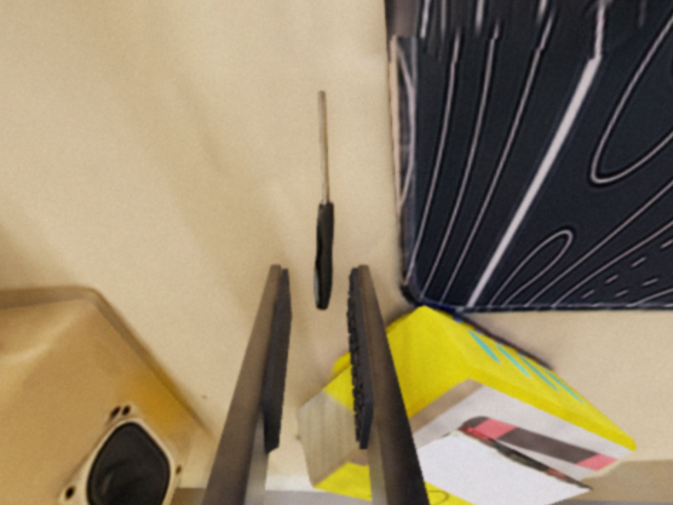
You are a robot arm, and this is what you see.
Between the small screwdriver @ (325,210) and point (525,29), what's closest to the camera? point (525,29)
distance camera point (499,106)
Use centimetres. around 8.7 centimetres
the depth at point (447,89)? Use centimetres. around 8.5 centimetres
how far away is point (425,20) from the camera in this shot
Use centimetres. around 7.6 centimetres
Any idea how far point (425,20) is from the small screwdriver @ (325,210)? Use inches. around 2.2 inches
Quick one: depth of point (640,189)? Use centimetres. around 9.9 centimetres
